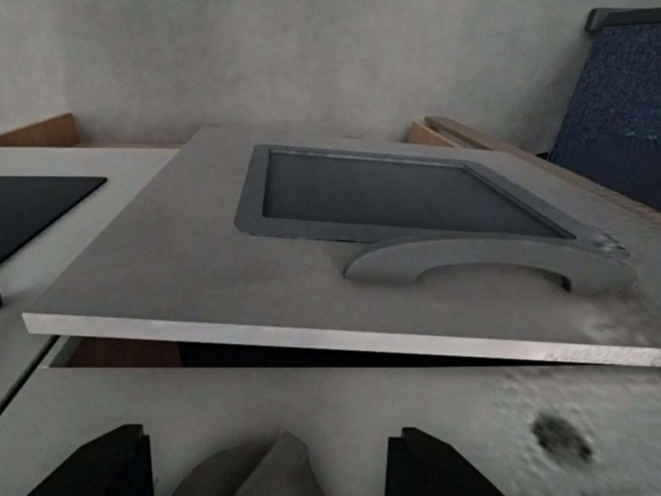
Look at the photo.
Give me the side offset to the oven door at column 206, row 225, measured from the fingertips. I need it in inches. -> 1.5 inches left
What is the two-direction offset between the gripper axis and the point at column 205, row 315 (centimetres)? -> 2.5 centimetres left and 1.5 centimetres up
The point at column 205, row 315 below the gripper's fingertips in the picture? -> no
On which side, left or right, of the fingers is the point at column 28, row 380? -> left
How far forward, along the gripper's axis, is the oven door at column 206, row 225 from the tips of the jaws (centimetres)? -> 11.3 centimetres
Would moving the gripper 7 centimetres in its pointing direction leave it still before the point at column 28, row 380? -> no
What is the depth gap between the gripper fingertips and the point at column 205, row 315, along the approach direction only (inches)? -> 1.9 inches
